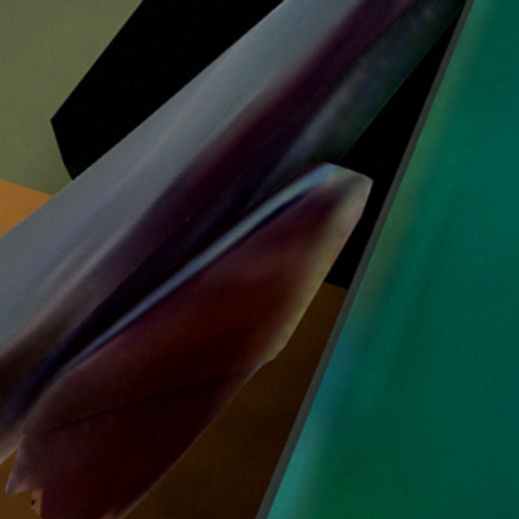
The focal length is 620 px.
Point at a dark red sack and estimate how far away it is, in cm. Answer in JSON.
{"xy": [151, 348], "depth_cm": 20.8}
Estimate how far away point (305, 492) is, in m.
0.109
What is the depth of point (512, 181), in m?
0.138
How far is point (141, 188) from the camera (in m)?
0.233
